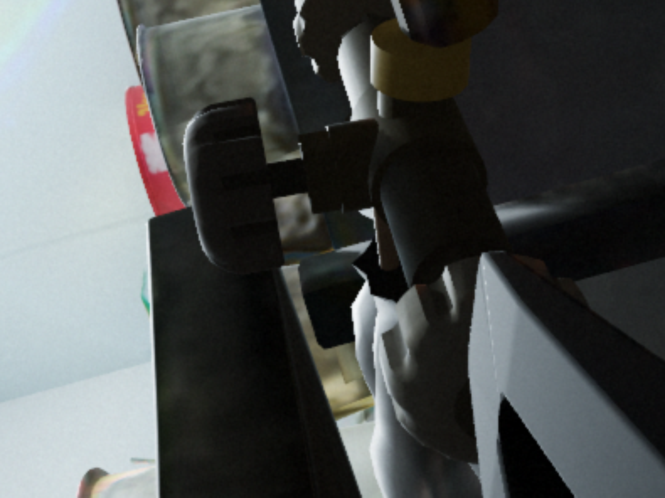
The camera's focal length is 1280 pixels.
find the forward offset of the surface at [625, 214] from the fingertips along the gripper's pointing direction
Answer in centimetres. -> about 28.7cm
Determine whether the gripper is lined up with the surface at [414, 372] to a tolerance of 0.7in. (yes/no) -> no
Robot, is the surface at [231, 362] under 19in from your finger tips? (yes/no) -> yes
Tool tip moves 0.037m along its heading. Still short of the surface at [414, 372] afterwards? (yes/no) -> no
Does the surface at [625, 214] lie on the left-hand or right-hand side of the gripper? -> right
